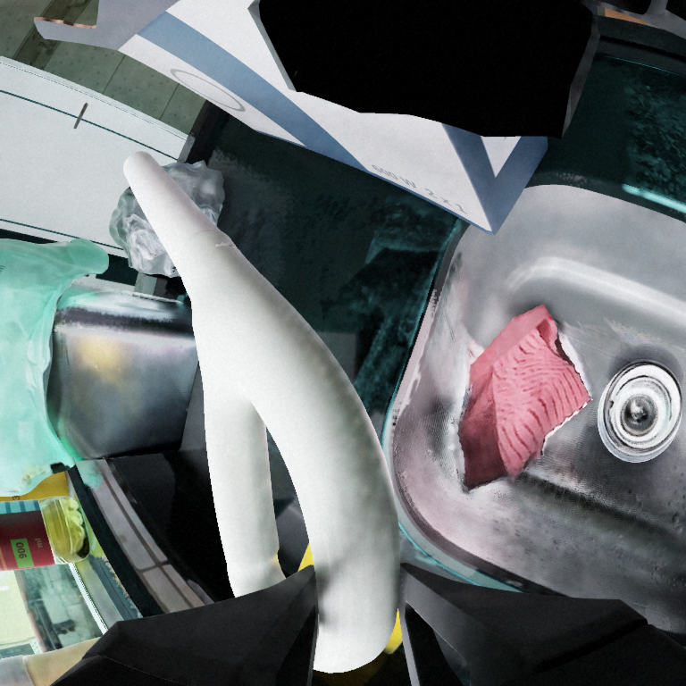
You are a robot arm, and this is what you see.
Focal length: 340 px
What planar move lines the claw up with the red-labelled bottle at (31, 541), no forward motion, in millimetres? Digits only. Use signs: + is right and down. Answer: -322, 115
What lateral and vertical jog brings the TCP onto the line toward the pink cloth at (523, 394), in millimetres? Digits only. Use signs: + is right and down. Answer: 172, -46
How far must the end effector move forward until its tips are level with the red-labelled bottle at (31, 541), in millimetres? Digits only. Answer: 122
